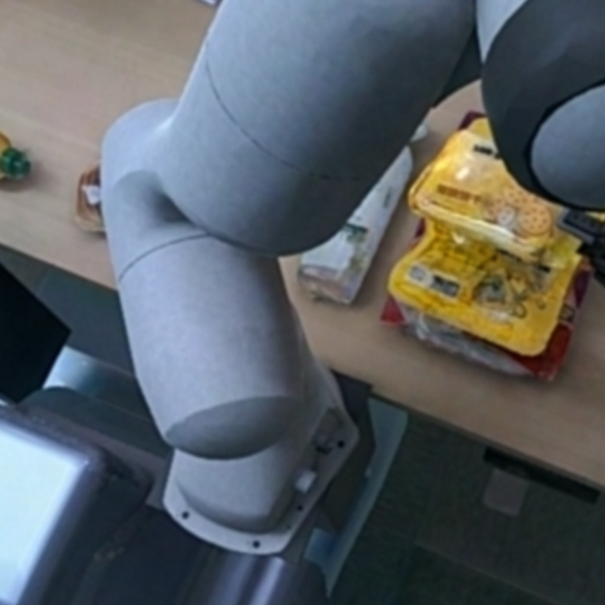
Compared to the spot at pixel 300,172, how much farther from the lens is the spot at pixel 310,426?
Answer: Around 15.1 inches deeper.
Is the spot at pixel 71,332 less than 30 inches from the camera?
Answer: no
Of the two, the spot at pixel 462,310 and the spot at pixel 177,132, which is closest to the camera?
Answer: The spot at pixel 177,132 is in front.
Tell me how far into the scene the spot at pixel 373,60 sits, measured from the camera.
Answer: About 14.7 inches.
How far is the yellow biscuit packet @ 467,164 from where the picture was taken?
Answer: 31.8 inches.
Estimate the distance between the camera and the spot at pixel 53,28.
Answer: Looks like 45.0 inches.
